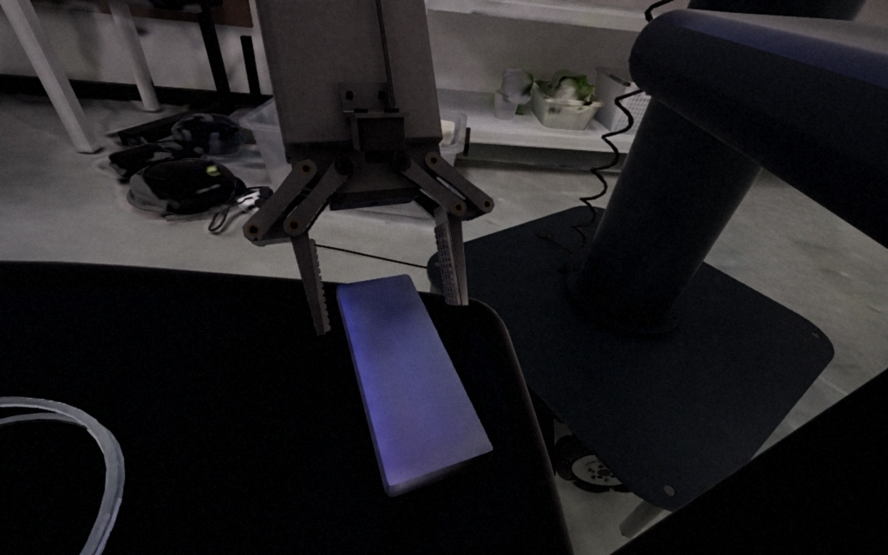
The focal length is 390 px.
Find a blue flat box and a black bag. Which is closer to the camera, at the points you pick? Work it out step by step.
Blue flat box: at (431, 411), depth ~ 21.0 cm
Black bag: at (152, 184), depth ~ 113.0 cm
Comparison: 21.0 < 113.0
Closer: blue flat box
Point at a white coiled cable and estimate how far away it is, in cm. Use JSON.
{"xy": [89, 422], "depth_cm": 19.3}
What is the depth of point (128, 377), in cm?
22.7
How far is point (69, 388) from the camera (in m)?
0.219
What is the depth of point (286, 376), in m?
0.238
